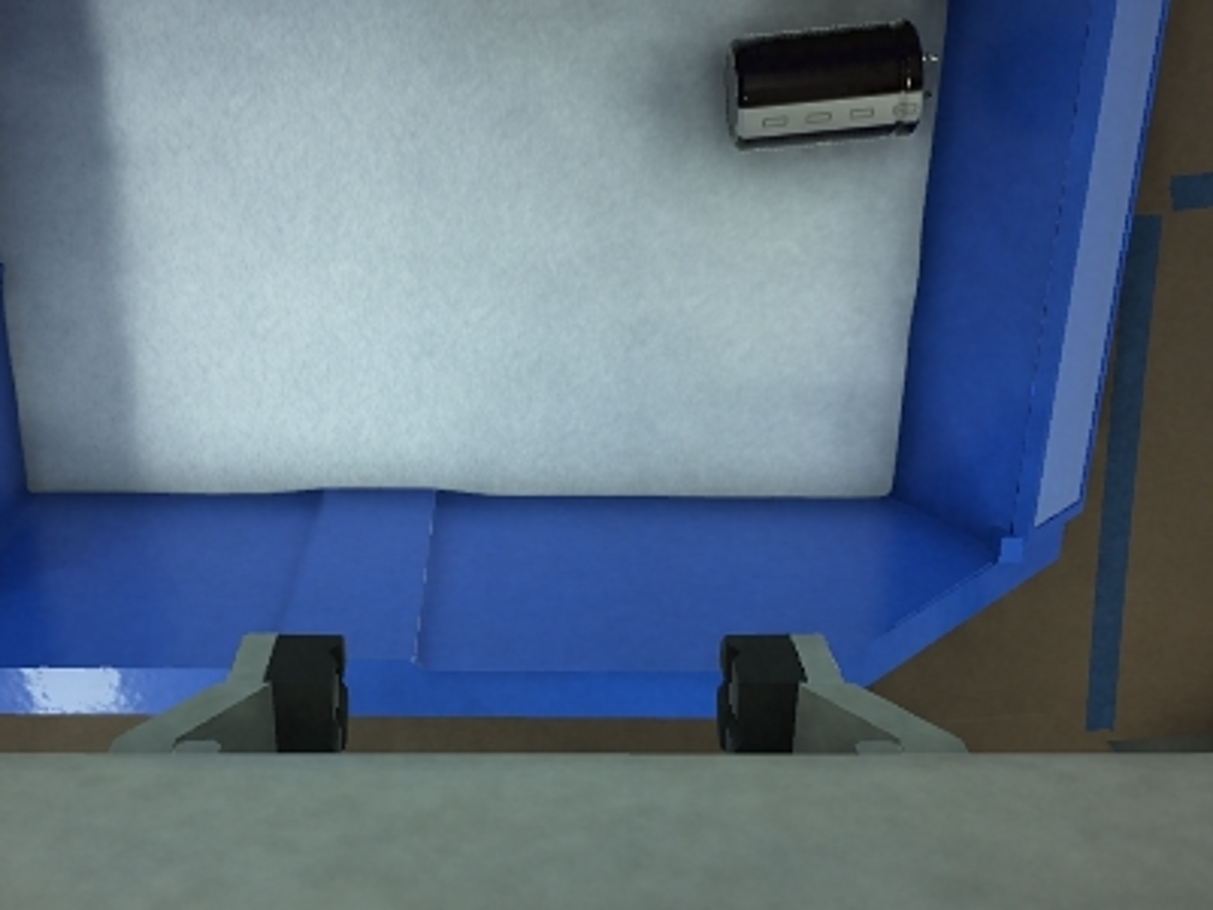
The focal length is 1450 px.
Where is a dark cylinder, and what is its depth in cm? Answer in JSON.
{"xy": [763, 89], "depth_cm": 36.3}
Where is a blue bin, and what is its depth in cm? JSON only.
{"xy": [573, 581], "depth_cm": 38.4}
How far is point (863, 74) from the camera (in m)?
0.362
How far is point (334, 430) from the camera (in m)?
0.428
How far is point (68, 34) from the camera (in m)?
0.386
